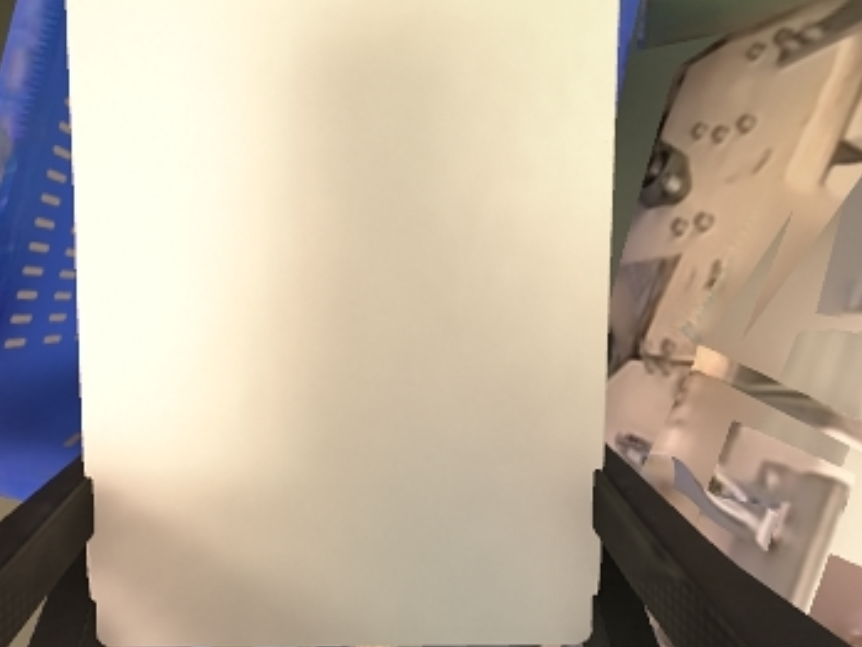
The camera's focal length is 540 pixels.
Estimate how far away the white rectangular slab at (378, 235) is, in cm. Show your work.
Physical size: about 8.3 cm
Opposite edges: (77, 235), (610, 235)
Size in the image = 610 - 77 = 533 px
Distance from the camera = focal length * physical size / size in the image = 540 * 8.3 / 533 = 8.4 cm
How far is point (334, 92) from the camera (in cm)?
8.2
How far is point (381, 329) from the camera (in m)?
0.084
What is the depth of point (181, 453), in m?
0.086
